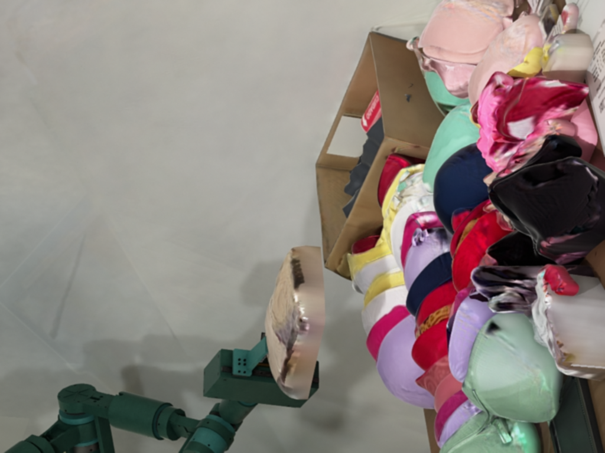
The z-distance from the camera to the bright pink underwear near (x=497, y=84) is 9.4 feet.
The actual distance between the white garment near (x=571, y=319) and the surface at (x=371, y=259) is close to 2.1 feet.
Along the camera's viewing axis, the beige bagged garment near (x=298, y=317) is 9.8 feet out.
Looking at the white garment near (x=571, y=319) and the surface at (x=361, y=78), the camera sits closer to the white garment near (x=571, y=319).
The beige bagged garment near (x=298, y=317) and the surface at (x=27, y=443) sit about 2.2 feet from each other.
Relative to the camera, the surface at (x=368, y=177) sits at a depth of 10.8 feet.
